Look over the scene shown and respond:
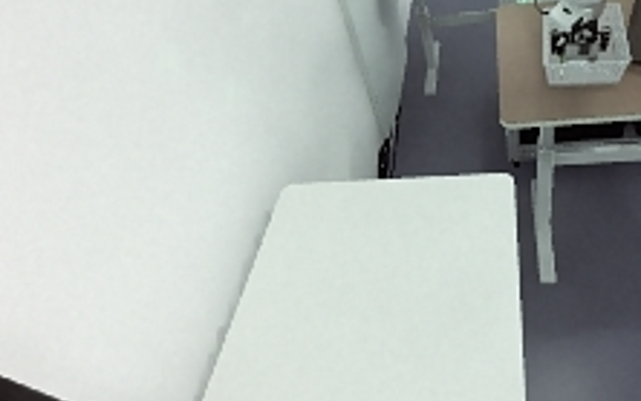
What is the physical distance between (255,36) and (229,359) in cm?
80.0

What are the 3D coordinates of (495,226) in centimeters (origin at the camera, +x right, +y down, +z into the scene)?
(39.4, 5.7, 93.9)

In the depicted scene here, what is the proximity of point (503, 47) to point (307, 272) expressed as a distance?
0.865 m

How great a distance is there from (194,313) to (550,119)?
89.8cm

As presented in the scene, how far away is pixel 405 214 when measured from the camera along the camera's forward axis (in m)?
1.051

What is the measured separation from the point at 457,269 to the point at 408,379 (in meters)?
0.240

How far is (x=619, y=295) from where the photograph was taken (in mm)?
1485

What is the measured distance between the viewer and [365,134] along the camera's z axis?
212.6cm

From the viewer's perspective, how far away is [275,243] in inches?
44.64

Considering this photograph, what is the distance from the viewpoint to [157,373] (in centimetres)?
90.7

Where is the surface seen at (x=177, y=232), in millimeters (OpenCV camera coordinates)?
(-238, 60, 977)

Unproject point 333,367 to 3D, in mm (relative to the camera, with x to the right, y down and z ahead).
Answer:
(44, 312, 877)

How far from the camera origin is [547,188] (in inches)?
60.99

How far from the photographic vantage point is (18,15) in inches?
29.03

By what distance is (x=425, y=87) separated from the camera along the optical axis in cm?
263.0

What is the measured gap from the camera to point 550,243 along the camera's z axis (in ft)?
5.558
